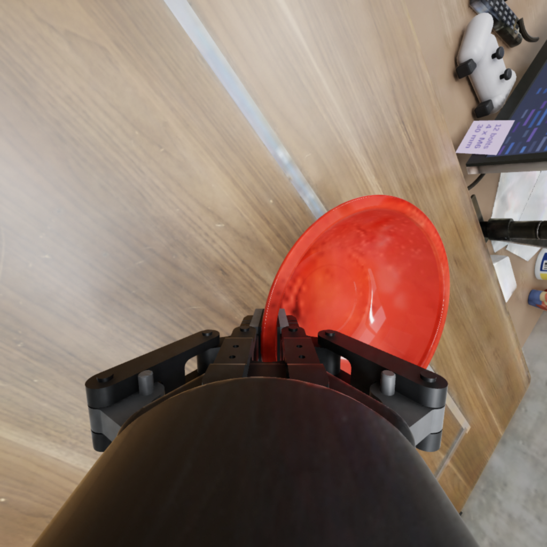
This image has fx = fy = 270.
Query: Out of the spot at (401, 262) and the white game controller seen at (478, 67), which is closer in?
Result: Measured from the camera, the closer of the spot at (401, 262) and the white game controller seen at (478, 67) is the spot at (401, 262).
Query: Tell me the distance between the spot at (38, 347) and the white game controller seen at (478, 67). Report lengths in cm.
Result: Between the spot at (38, 347) and the white game controller seen at (478, 67), the distance is 74.4 centimetres.
Query: What's the camera depth reading for the spot at (358, 443) (cm)?
Result: The scene depth at the spot at (358, 443) is 3.7 centimetres.
Query: the depth at the spot at (38, 347) (cm)?
Result: From the lens, the spot at (38, 347) is about 21.8 centimetres away.
Query: Tell me the distance from the viewpoint to the spot at (204, 94). Report lengths in cm.
Result: The depth of the spot at (204, 94) is 24.6 centimetres.
Query: I'd like to know which is nearer the camera: the spot at (481, 498) or the spot at (197, 220).
Result: Depth-wise, of the spot at (481, 498) and the spot at (197, 220), the nearer is the spot at (197, 220).
Query: How far does the camera sit from the spot at (389, 341) (cm)?
Result: The camera is separated from the spot at (389, 341) by 23.4 centimetres.
